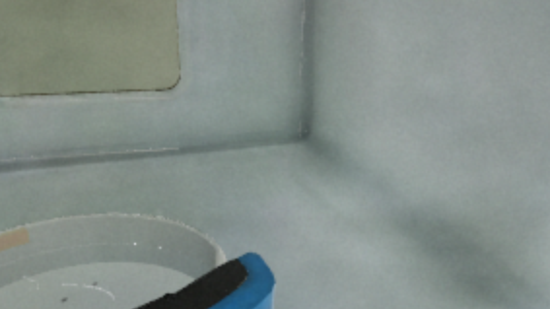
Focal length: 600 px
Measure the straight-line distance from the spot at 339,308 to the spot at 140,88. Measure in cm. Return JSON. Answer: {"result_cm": 19.6}
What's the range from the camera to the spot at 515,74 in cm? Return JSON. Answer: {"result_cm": 19.6}
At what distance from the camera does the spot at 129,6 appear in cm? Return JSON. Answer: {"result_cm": 33.2}
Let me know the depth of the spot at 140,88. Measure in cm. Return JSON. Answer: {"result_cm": 34.6}
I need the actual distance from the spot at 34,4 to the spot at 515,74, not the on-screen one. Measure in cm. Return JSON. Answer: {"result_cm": 24.2}
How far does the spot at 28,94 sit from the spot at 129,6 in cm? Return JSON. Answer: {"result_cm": 7.1}
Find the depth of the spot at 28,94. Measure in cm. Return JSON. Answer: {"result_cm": 32.9}
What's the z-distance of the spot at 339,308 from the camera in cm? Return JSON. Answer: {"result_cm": 20.2}
